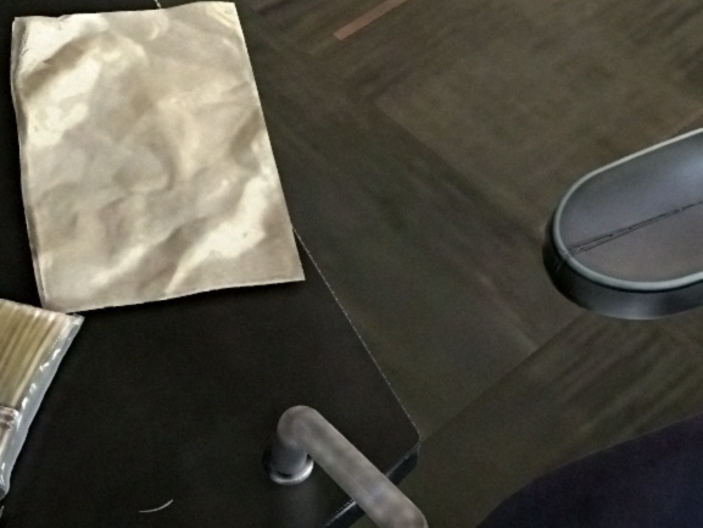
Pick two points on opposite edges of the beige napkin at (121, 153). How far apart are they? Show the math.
Actual size ≈ 10.6 cm
Endpoints: (20, 168), (267, 133)
Size in the image = √((267 − 20)² + (168 − 133)²) = 249 px
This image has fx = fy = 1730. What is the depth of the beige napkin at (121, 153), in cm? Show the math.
Distance from the camera = focal length × actual size / size in the image = 1730 × 10.6 / 249 = 73.6 cm
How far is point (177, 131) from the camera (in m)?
0.742
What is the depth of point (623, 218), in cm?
81.8
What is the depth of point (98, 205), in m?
0.715
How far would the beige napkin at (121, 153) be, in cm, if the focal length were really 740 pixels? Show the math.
Distance from the camera = focal length × actual size / size in the image = 740 × 10.6 / 249 = 31.5 cm
